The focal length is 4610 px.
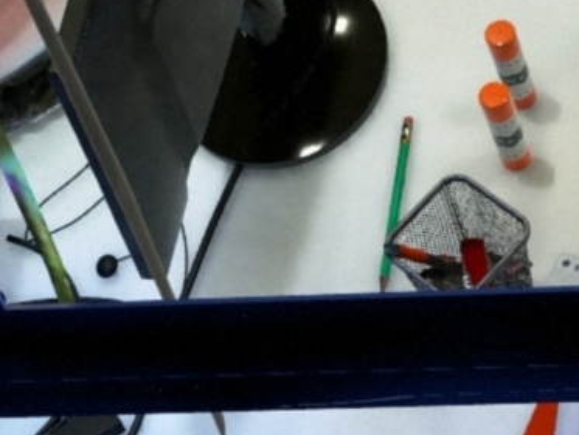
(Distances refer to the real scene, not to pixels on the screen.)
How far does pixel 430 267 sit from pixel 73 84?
64.8 cm

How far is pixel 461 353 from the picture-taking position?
3468 mm

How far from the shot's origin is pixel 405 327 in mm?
3440

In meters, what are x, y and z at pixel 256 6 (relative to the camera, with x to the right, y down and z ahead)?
(-0.028, -0.178, 3.916)

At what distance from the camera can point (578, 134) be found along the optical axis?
155.50 inches

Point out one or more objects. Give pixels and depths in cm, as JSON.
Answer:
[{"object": "black mesh pen holder", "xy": [514, 215], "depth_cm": 379.1}]

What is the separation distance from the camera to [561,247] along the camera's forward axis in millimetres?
3895

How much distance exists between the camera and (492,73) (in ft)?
13.130

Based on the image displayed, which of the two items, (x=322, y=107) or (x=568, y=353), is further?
(x=322, y=107)

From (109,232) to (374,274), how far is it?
0.809 feet

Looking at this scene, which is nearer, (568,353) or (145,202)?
(568,353)

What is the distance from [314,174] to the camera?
399.0 cm

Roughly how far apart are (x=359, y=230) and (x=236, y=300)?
0.530 meters

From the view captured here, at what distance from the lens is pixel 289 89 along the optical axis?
4001 mm

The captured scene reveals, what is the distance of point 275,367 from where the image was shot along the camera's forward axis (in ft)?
11.530

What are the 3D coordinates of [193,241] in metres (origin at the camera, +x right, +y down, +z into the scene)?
(-0.083, 0.021, 3.983)

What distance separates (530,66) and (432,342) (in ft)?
1.946

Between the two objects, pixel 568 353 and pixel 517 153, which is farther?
pixel 517 153
